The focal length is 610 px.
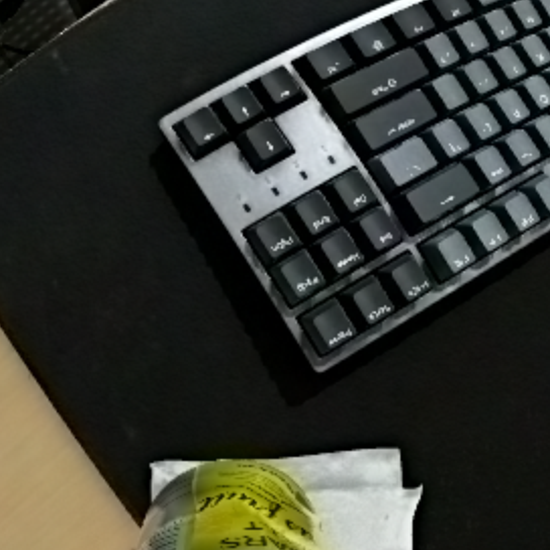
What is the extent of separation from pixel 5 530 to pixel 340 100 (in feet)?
0.849

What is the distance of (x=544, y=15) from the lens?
27.7cm

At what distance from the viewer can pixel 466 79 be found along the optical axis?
0.267 m

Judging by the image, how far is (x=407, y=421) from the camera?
11.03 inches

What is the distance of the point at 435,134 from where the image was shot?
0.849 ft

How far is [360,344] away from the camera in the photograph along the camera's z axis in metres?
0.254

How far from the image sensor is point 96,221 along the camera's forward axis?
0.902 feet

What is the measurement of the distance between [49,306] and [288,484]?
0.146m

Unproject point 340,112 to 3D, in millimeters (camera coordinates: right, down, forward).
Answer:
(29, -72, 261)

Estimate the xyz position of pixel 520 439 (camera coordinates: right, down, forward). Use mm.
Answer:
(127, 79, 285)

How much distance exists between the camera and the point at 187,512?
15.1cm

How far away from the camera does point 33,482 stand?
0.868 feet

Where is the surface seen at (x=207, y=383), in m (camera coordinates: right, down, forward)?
(-0.031, 0.049, 0.273)

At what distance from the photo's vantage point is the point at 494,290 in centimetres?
29.0
